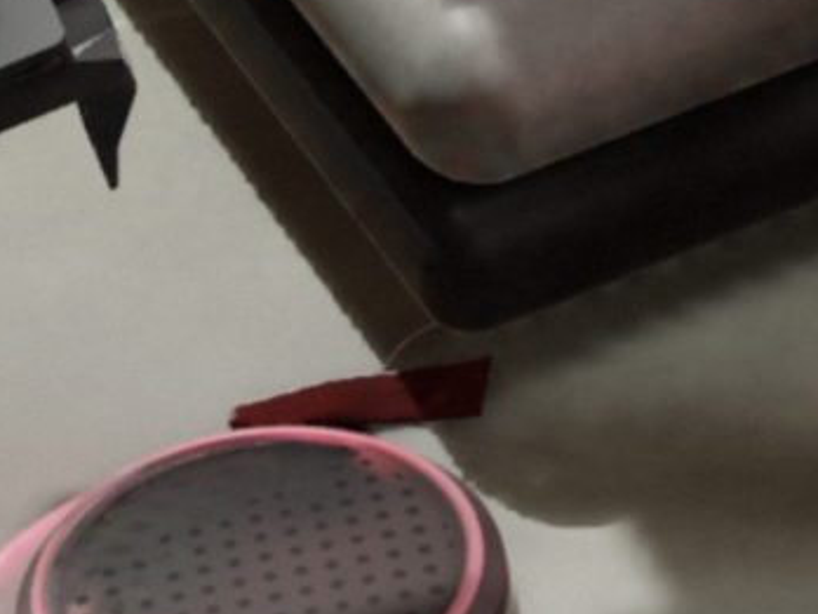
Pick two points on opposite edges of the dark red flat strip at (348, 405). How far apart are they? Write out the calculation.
Real span: about 11.5 cm
Endpoints: (228, 423), (485, 385)
Span in the image = sqrt((485 - 228)^2 + (423 - 385)^2) = 260 px
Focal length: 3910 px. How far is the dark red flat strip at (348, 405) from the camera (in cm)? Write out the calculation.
Distance = focal length * real span / span in the image = 3910 * 11.5 / 260 = 172.9 cm
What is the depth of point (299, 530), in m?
1.634
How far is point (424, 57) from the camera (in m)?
1.602
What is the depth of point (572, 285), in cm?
166.6
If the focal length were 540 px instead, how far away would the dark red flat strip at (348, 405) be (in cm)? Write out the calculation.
Distance = focal length * real span / span in the image = 540 * 11.5 / 260 = 23.9 cm
